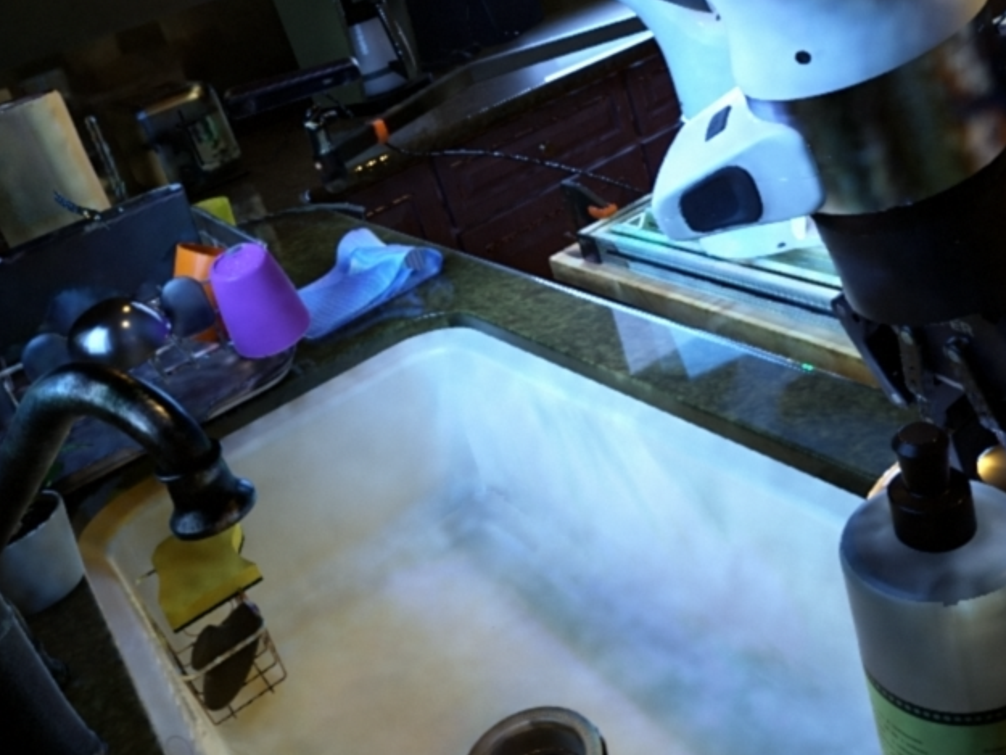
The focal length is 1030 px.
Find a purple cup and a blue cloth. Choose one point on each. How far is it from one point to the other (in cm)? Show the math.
Purple cup: at (258, 290), depth ≈ 92.1 cm
Blue cloth: at (358, 288), depth ≈ 115.2 cm
Difference across the image ≈ 4.0 cm
Depth difference = 115.2 − 92.1 = 23.1 cm
Straight-line distance = √(difference across the image² + depth difference²) = √(4.0² + 23.1²) = 23.4 cm
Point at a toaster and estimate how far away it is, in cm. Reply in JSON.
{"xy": [197, 155], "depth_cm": 185.6}
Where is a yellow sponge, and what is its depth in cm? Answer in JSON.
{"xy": [182, 564], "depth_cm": 87.1}
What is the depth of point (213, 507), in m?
0.398
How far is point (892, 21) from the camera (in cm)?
30.9
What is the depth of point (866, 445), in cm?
66.1
